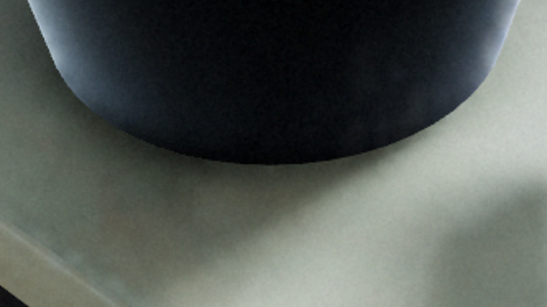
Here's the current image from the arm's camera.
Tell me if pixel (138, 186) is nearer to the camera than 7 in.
Yes.

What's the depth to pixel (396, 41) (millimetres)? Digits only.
110

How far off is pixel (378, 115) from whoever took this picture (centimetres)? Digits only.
11.9

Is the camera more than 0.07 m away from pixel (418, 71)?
Yes.

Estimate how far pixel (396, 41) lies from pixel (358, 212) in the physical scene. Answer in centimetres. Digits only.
2.0

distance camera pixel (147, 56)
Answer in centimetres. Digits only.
11.2

